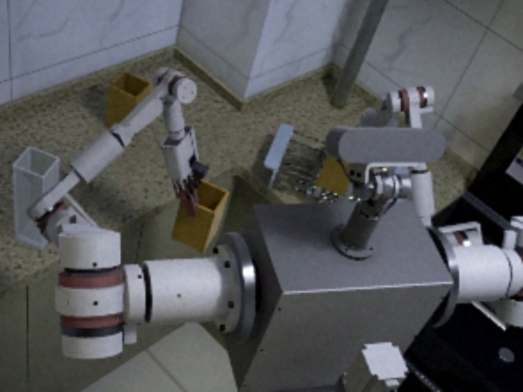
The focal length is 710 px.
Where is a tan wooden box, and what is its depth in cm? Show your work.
Position in the image: (213, 197)
Opposite edges: (185, 244), (213, 184)
Size in pixels = √((213 - 185)² + (244 - 184)²) = 66 px
Physical size ≈ 15.7 cm
Distance from the camera = focal length · physical size / size in pixels = 710 · 15.7 / 66 = 168.9 cm
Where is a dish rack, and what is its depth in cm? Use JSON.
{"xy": [270, 162], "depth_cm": 189.6}
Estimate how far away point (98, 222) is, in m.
1.747
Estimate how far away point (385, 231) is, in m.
1.065
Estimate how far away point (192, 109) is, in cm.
210.6
